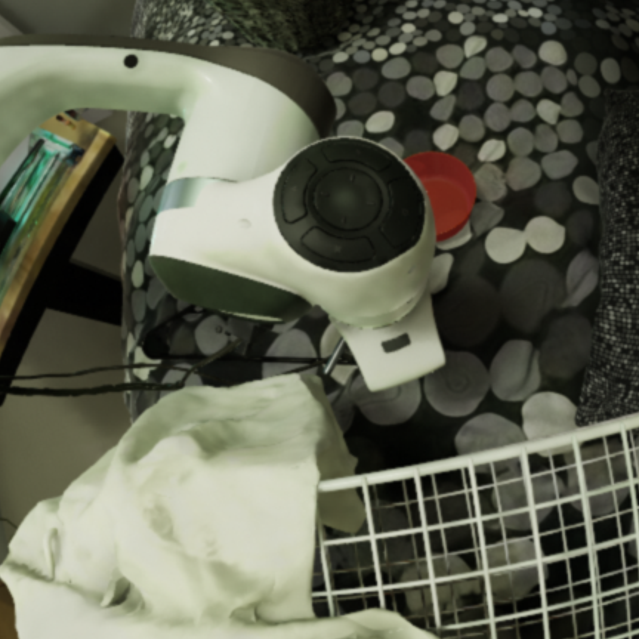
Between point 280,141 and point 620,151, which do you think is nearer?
point 280,141

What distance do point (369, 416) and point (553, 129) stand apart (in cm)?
47.2

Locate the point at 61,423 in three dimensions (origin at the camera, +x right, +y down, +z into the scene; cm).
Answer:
(-99.5, 37.3, 162.3)

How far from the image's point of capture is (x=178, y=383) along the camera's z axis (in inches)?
18.03

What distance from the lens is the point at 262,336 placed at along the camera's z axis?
41.0 cm

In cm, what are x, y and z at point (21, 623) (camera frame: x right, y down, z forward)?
(-19.2, 18.1, 21.6)

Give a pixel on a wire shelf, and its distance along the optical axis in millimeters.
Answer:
[437,466], 219 millimeters

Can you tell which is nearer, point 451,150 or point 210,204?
point 210,204

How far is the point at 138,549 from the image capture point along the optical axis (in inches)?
8.60

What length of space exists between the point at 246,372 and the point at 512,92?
0.537 metres

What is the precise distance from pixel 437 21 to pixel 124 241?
0.620 metres

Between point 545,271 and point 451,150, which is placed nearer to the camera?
point 545,271

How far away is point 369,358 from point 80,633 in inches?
10.52

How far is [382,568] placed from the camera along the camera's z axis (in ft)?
1.685

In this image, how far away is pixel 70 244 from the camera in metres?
0.809

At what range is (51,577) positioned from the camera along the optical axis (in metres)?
0.247

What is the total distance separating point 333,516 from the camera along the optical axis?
0.995 ft

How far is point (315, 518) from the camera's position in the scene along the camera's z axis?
0.730ft
